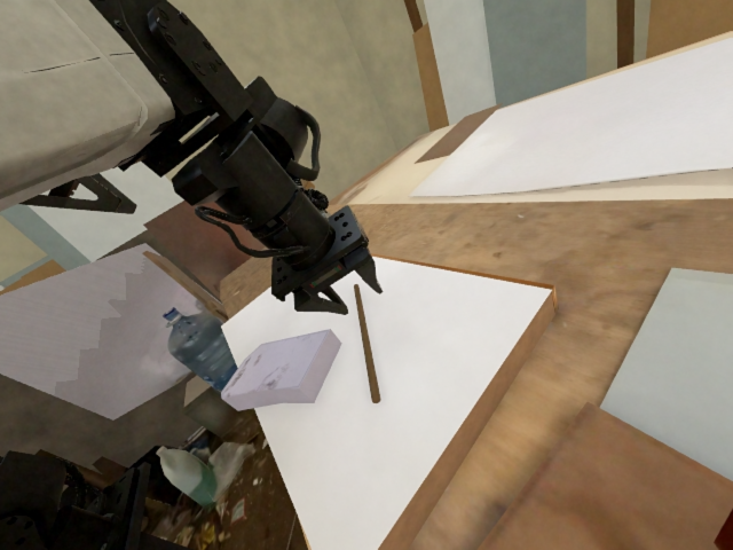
I'd like the distance from the camera to the large white sheet at (679,108). I need it in cm. Number only.
67.3
In terms of distance to the camera, which is greater: the white rectangular block at (269,377) or the long brown rod at (361,309)?
long brown rod
the camera and the point at (245,171) less than 15 centimeters apart? Reply YES or NO.
NO
